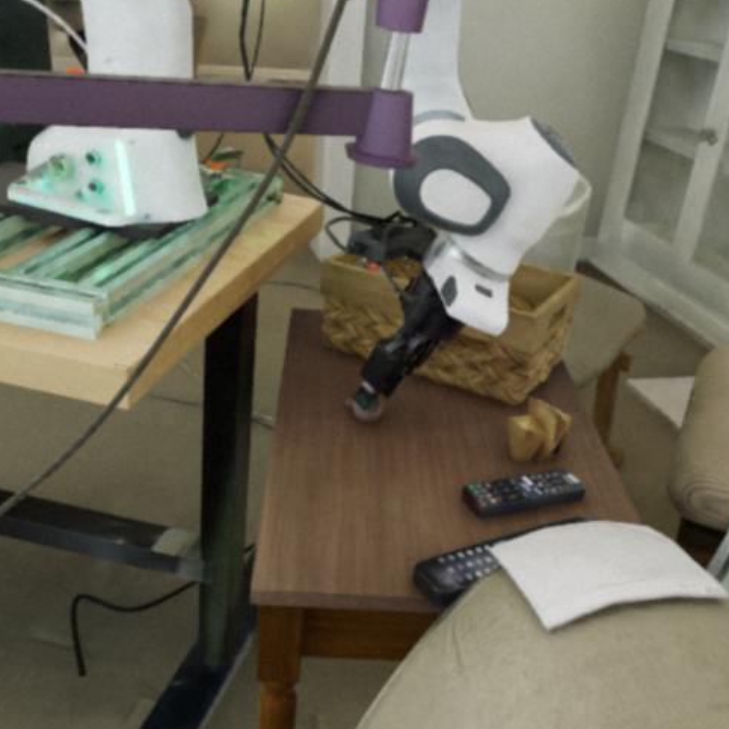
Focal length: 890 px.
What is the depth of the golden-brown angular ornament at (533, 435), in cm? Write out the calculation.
Actual size ≈ 7.8 cm
Edge pixels: (520, 463), (549, 404)
Apparent size = √((549 − 520)² + (463 − 404)²) = 66 px
Distance from the camera = focal length × actual size / apparent size = 890 × 7.8 / 66 = 105.2 cm
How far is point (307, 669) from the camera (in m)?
1.52
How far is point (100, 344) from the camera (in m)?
0.82
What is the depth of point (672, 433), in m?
2.38
